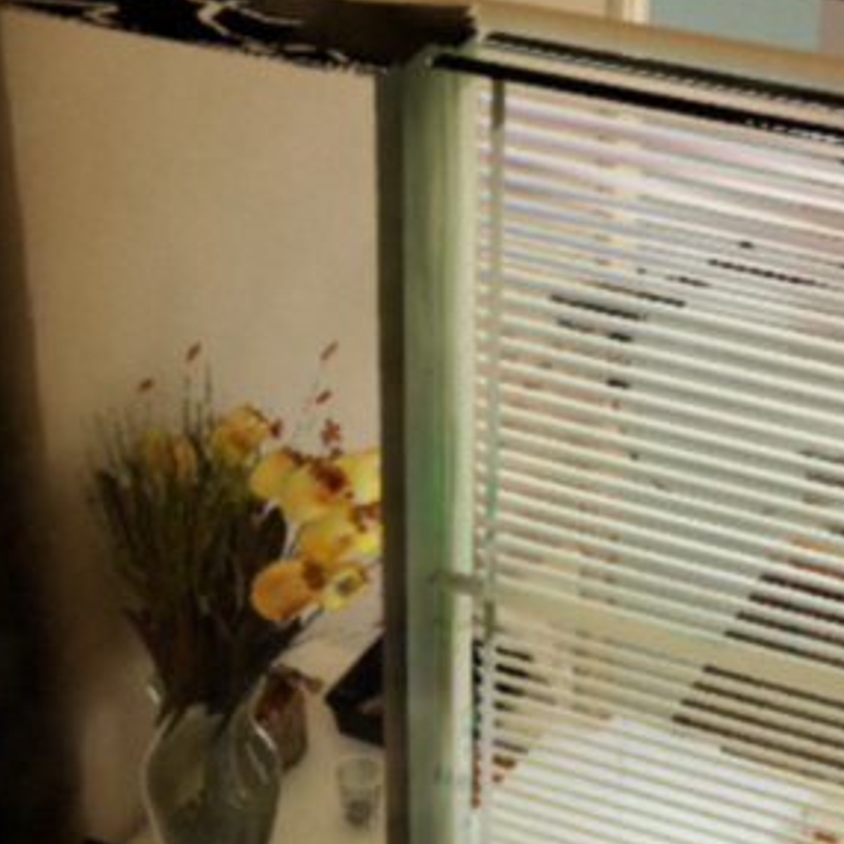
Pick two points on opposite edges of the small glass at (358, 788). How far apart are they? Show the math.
True size ≈ 7.4 cm
Endpoints: (358, 755), (358, 829)
Apparent size = 829 - 755 = 74 px
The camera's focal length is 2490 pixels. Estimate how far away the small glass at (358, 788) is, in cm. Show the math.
Depth = focal length · true size / apparent size = 2490 · 7.4 / 74 = 249.0 cm
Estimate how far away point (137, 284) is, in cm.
220.6
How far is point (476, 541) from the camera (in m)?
3.207
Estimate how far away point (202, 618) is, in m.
2.232
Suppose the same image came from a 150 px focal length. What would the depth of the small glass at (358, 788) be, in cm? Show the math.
Depth = focal length · true size / apparent size = 150 · 7.4 / 74 = 15.0 cm
